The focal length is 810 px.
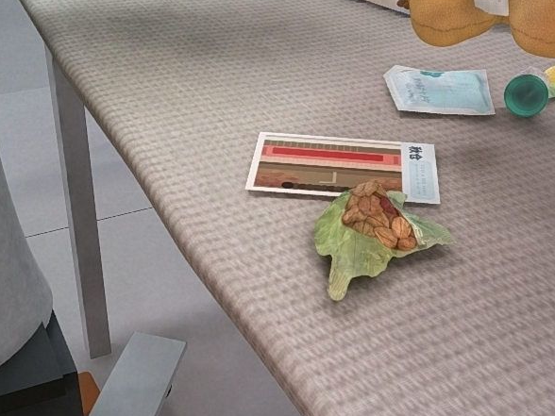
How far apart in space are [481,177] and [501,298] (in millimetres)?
149

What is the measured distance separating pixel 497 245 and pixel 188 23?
48.3 cm

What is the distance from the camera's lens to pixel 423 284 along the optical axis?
1.644ft

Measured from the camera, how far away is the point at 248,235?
0.54m

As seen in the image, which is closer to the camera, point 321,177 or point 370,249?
point 370,249

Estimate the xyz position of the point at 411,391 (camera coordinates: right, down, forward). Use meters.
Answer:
(0.070, 0.096, 0.422)

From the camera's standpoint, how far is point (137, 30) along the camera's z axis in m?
0.87

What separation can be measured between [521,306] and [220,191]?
0.23m

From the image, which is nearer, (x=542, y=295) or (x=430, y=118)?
(x=542, y=295)

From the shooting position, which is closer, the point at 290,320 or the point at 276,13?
the point at 290,320

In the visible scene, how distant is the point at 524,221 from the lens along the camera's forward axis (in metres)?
0.57

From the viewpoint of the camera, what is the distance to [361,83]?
763 mm

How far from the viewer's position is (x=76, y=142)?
1.25 m

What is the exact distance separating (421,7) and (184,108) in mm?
244

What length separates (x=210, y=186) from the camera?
59.5 cm

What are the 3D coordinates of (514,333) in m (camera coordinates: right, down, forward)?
(0.136, 0.072, 0.464)

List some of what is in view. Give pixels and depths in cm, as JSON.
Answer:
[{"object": "white green packet", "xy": [446, 91], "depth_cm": 71.7}, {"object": "card", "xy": [288, 168], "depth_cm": 61.1}, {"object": "yellow feather shuttlecock toy", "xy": [529, 102], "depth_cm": 69.6}]

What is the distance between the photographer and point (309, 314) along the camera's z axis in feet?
1.55
